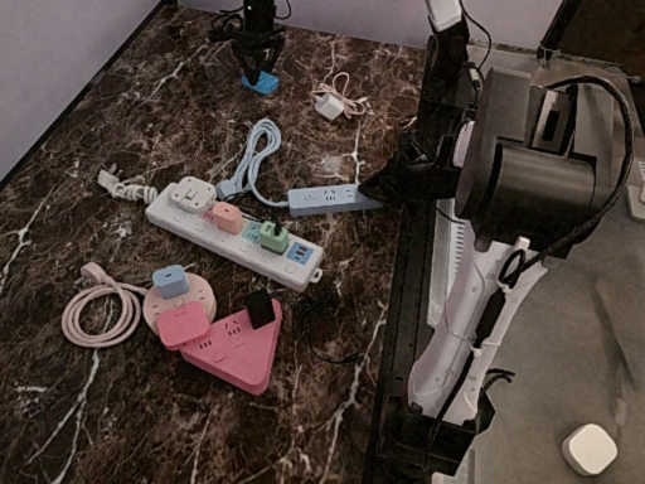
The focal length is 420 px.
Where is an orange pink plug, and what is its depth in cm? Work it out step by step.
Location: (223, 218)
Edges: (212, 212), (243, 224)
Size in pixels = sqrt((243 - 212)^2 + (224 - 212)^2) = 33 px
Real size: about 5.2 cm
Distance from the camera = focal length * real size / size in pixels = 420 * 5.2 / 33 = 66.2 cm
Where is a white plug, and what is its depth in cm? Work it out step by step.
Location: (330, 107)
Edges: (315, 96), (338, 113)
Size in pixels = sqrt((338 - 315)^2 + (113 - 96)^2) = 29 px
Real size: about 6.2 cm
Distance from the camera = focal length * real size / size in pixels = 420 * 6.2 / 29 = 89.8 cm
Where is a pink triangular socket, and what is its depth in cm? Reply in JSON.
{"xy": [227, 354], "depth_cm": 56.3}
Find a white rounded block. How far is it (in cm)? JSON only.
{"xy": [590, 455], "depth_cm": 53.4}
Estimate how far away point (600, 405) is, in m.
0.592
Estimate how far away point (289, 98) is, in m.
0.929
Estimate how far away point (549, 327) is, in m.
0.654
